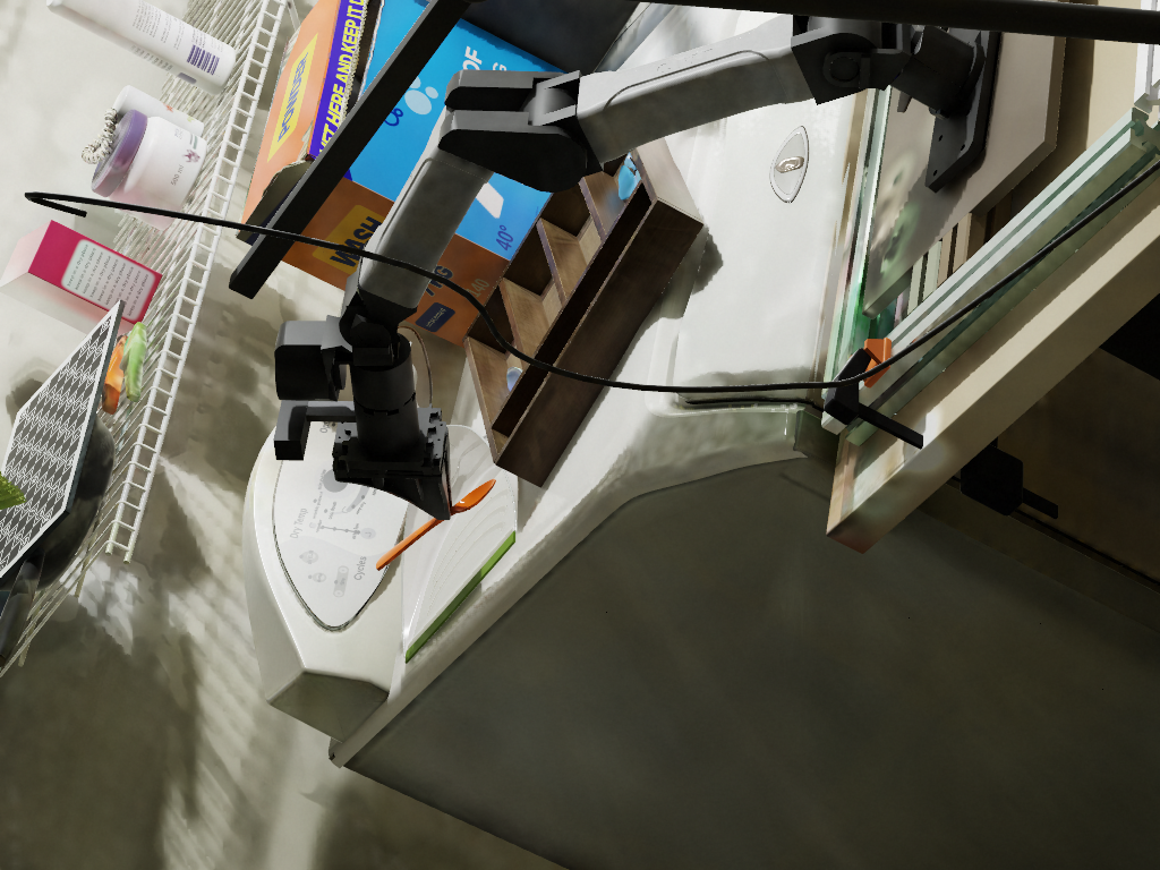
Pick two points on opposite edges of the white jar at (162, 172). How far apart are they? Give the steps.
Real span ≈ 6.7 cm
Edges: (134, 158), (193, 188)
Span in the image = √((193 - 134)² + (188 - 158)²) = 66 px
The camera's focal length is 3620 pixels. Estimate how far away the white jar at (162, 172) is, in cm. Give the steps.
Depth = focal length · real span / span in the image = 3620 · 6.7 / 66 = 367.5 cm
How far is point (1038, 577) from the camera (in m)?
3.126
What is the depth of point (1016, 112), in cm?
293.2
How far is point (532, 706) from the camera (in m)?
3.395
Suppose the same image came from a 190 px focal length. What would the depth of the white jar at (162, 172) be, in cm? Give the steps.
Depth = focal length · real span / span in the image = 190 · 6.7 / 66 = 19.3 cm
